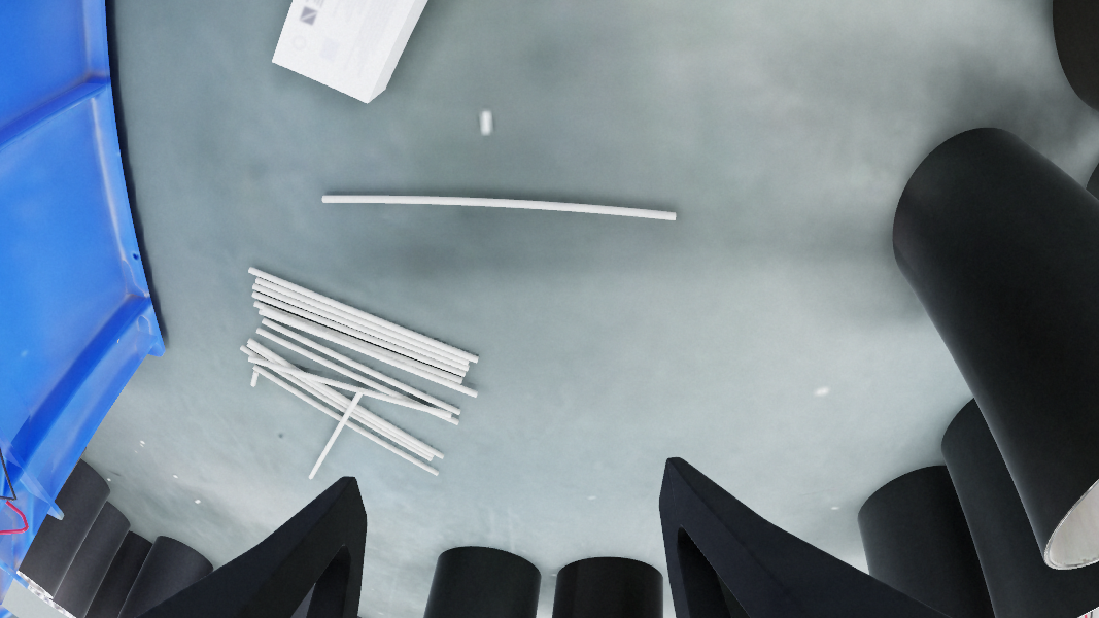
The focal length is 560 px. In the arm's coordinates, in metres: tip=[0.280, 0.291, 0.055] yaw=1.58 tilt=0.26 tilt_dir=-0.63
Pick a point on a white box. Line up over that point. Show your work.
White box: at (341, 48)
Going straight down, the gripper lands at: (563, 181)
Gap right in the image ≈ -0.081 m
Gap up in the image ≈ 0.065 m
Image right, in the arm's axes = (cos(yaw), sin(yaw)) = (cos(1.58), sin(1.58)) = (-0.009, 1.000)
Image up, in the arm's axes = (-sin(yaw), cos(yaw)) = (-1.000, -0.009)
Move = gap right × image right + gap up × image up = -0.081 × (-0.009, 1.000) + 0.065 × (-1.000, -0.009) = (-0.064, -0.082) m
New position = tip + move = (0.280, 0.291) + (-0.064, -0.082) = (0.216, 0.209) m
Length of the move = √((-0.064)² + (-0.082)²) = 0.104 m
Lined up to begin with (within 0.02 m)? 0.104 ≥ 0.02, so no
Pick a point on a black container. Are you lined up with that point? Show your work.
Black container: at (473, 615)
Going straight down, the gripper lands at: (563, 181)
Gap right in the image ≈ -0.053 m
Gap up in the image ≈ -0.319 m
Image right, in the arm's axes = (cos(yaw), sin(yaw)) = (cos(1.58), sin(1.58)) = (-0.009, 1.000)
Image up, in the arm's axes = (-sin(yaw), cos(yaw)) = (-1.000, -0.009)
Move = gap right × image right + gap up × image up = -0.053 × (-0.009, 1.000) + (-0.319) × (-1.000, -0.009) = (0.319, -0.050) m
New position = tip + move = (0.280, 0.291) + (0.319, -0.050) = (0.599, 0.241) m
Length of the move = √(0.319² + (-0.050)²) = 0.323 m
Lined up (within 0.02 m)? 0.323 ≥ 0.02, so no
